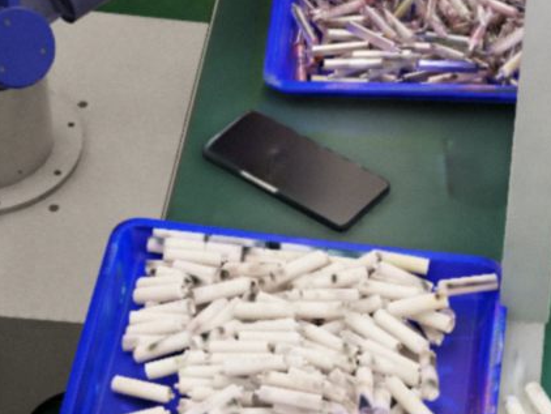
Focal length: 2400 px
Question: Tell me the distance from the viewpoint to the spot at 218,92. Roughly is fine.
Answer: 2.3 m.

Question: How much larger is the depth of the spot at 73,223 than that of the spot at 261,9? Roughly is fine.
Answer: 0.4 m.

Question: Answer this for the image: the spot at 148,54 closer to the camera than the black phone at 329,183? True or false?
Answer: False.

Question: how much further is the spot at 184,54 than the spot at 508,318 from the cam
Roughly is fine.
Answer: 1.0 m.

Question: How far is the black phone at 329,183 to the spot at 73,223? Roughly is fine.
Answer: 0.7 m.

